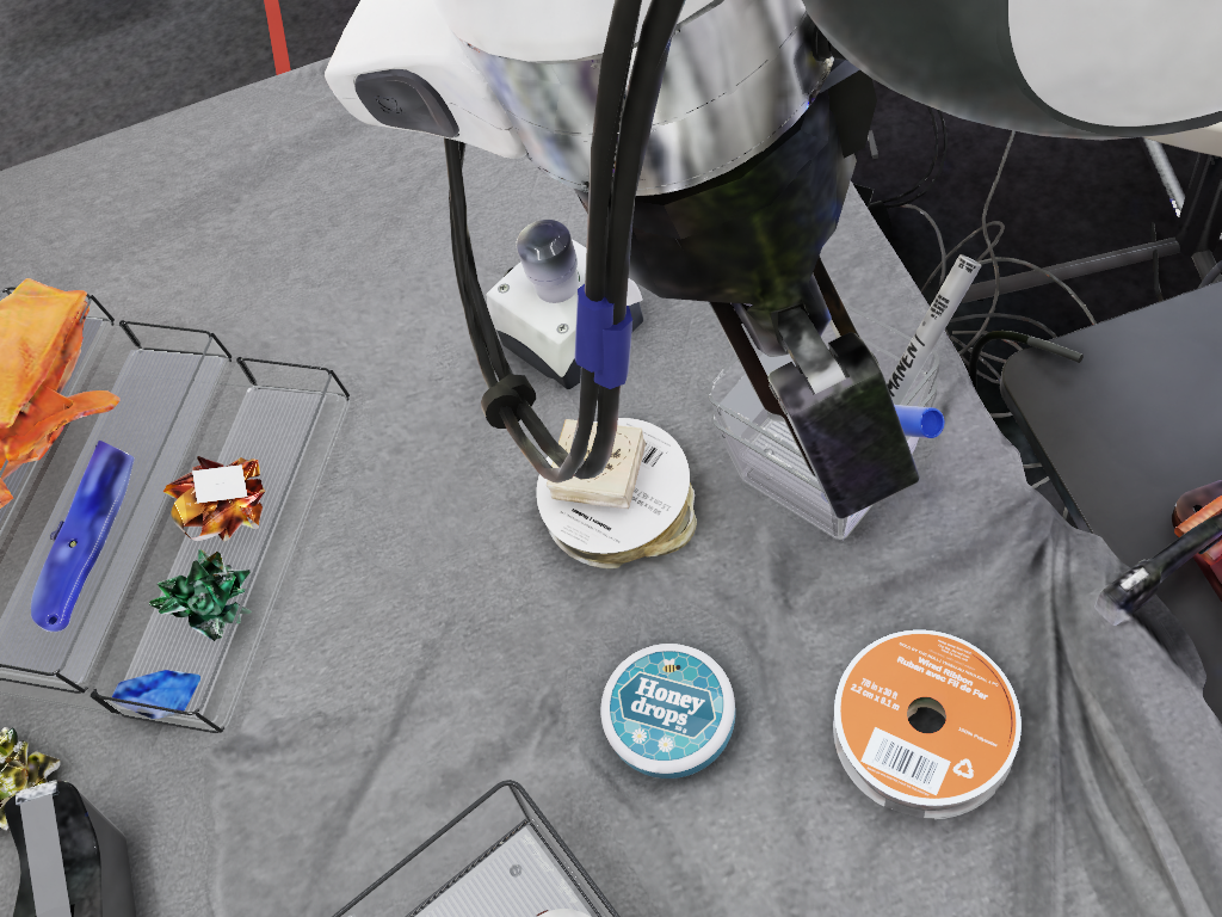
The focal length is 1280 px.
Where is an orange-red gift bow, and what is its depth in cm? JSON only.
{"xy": [211, 482], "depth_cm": 83.7}
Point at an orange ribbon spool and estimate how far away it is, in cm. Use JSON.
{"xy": [888, 694], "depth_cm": 70.7}
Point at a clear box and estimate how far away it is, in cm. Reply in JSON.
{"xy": [809, 506], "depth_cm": 76.7}
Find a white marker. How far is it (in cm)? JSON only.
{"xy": [926, 345], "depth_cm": 71.7}
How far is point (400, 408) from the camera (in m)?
0.901
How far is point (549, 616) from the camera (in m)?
0.796
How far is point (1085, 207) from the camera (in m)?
1.785
